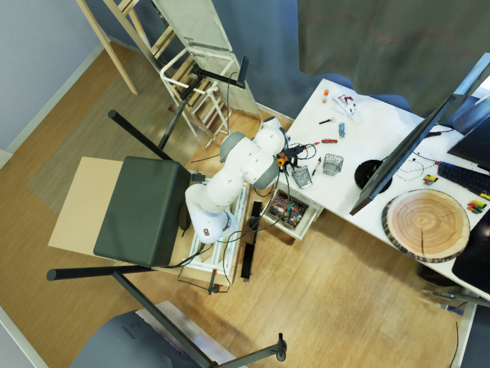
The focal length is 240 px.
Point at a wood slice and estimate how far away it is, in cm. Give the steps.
Pixel: (416, 213)
Opposite edges: (425, 188), (425, 262)
Span in the image = 262 - 188 = 74 px
True span ≈ 36.3 cm
Depth = focal length * true span / span in the image = 240 * 36.3 / 74 = 117.7 cm
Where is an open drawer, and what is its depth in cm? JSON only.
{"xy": [288, 231], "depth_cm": 159.5}
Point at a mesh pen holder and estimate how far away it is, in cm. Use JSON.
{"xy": [326, 165], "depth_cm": 140.4}
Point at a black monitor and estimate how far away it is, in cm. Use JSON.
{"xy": [381, 171], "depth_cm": 98.2}
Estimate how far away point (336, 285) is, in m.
1.867
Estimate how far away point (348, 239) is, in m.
1.949
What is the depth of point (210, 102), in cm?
255.4
